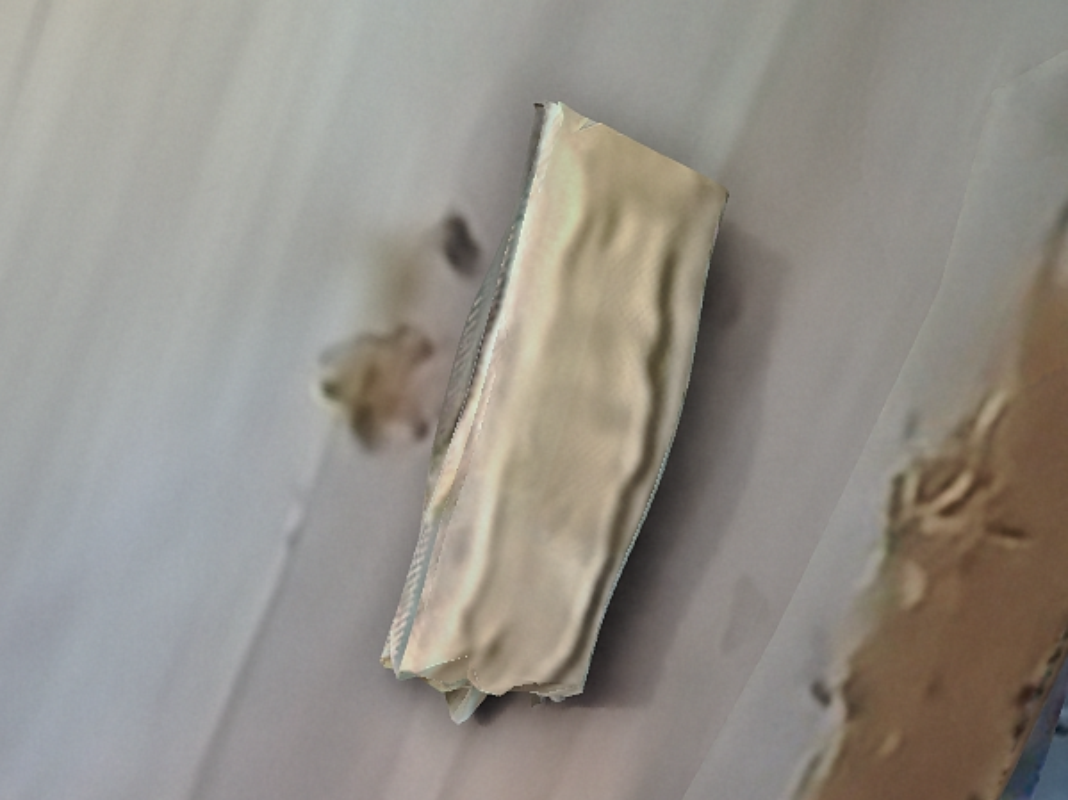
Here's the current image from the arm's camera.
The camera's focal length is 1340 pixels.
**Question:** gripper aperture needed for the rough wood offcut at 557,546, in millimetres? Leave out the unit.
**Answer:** 24

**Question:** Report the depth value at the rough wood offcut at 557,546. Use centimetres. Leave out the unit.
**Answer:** 13.1

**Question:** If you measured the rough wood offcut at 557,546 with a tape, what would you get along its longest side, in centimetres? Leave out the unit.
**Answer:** 6.1

